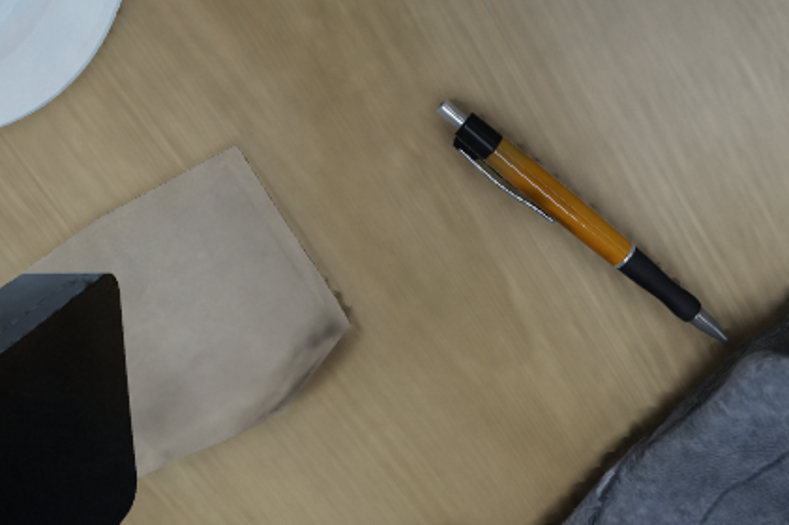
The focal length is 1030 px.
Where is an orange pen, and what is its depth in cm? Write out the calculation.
Position in the image: (553, 192)
Endpoints: (436, 109), (727, 342)
Apparent size = √((727 - 436)² + (342 - 109)²) = 373 px
True size ≈ 13.8 cm
Depth = focal length · true size / apparent size = 1030 · 13.8 / 373 = 38.1 cm
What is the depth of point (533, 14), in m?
0.352
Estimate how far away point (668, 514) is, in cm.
39.8
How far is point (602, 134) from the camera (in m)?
0.367
